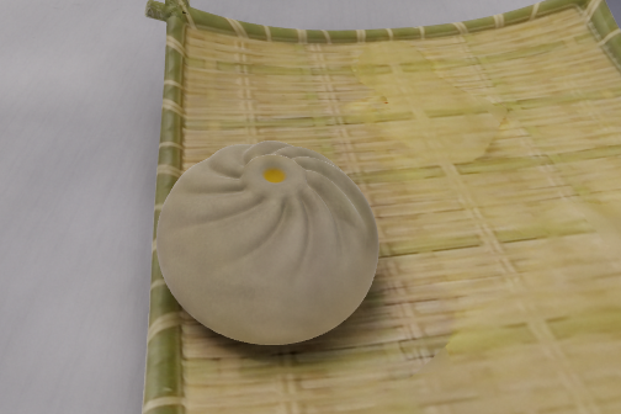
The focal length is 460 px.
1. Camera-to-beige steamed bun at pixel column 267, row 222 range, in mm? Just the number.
102
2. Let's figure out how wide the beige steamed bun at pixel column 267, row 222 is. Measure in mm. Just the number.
54
